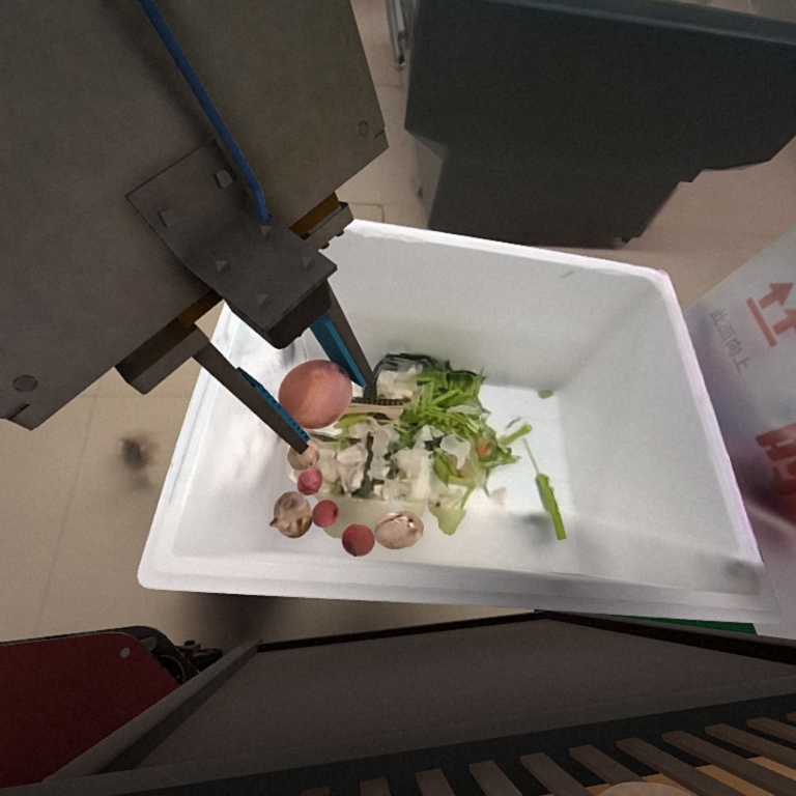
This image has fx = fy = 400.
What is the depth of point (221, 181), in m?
0.106
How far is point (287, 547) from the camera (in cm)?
60.4
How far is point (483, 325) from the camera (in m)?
0.671
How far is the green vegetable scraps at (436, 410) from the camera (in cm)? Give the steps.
Real size: about 10.7 cm
Edges: (436, 431), (438, 373)
Apparent size = sqrt((438 - 436)^2 + (431 - 373)^2) = 58 px
Depth = focal length * real size / apparent size = 400 * 10.7 / 58 = 73.8 cm
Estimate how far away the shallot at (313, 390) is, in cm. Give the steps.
Real size: about 3.3 cm
Edges: (292, 369), (340, 417)
Apparent size = sqrt((340 - 292)^2 + (417 - 369)^2) = 68 px
Depth = focal length * real size / apparent size = 400 * 3.3 / 68 = 19.4 cm
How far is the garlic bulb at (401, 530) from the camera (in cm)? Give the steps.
Real size: about 7.5 cm
Edges: (375, 530), (423, 530)
Apparent size = 423 - 375 = 48 px
Depth = focal length * real size / apparent size = 400 * 7.5 / 48 = 62.5 cm
